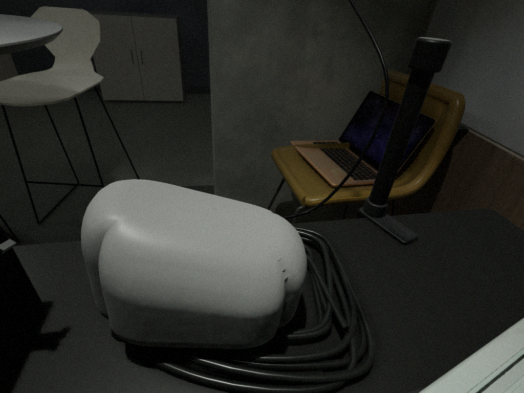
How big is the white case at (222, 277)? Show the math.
True size ~ 14.6 cm
Endpoints: (81, 250), (300, 293)
Size in pixels = sqrt((300 - 81)**2 + (293 - 250)**2) = 223 px
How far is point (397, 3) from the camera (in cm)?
100.2
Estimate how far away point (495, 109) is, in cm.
80.8
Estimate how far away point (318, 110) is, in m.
1.176
